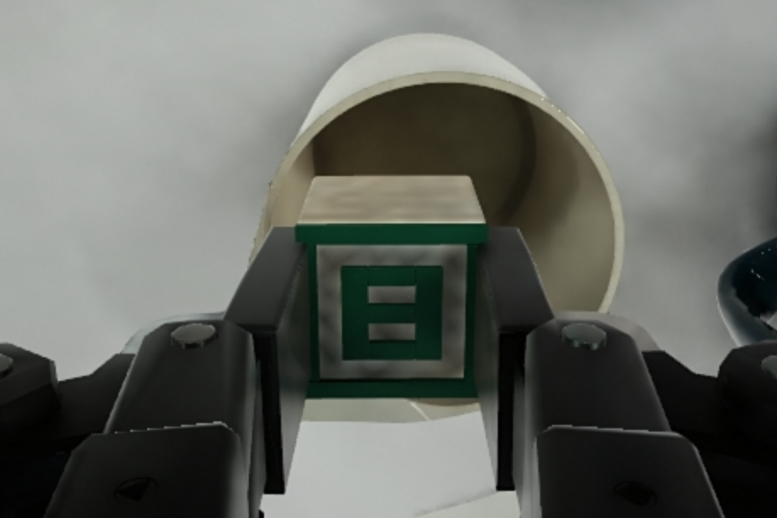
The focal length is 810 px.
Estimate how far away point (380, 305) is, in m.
0.120
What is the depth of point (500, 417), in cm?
9.2
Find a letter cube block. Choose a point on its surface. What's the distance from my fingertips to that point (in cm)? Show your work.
Where the fingertips would meet: pixel (391, 287), depth ≈ 12.8 cm
Letter cube block: pixel (388, 320), depth ≈ 12.0 cm
Ahead = object depth - fingertip depth = 12.0 - 12.8 = -0.8 cm
Right of the fingertips ≈ 0.0 cm
Down from the fingertips ≈ 0.4 cm
Total distance = sqrt(ahead^2 + right^2 + down^2) = sqrt((-0.8)^2 + 0.0^2 + 0.4^2) = 0.9 cm
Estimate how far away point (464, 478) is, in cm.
30.8
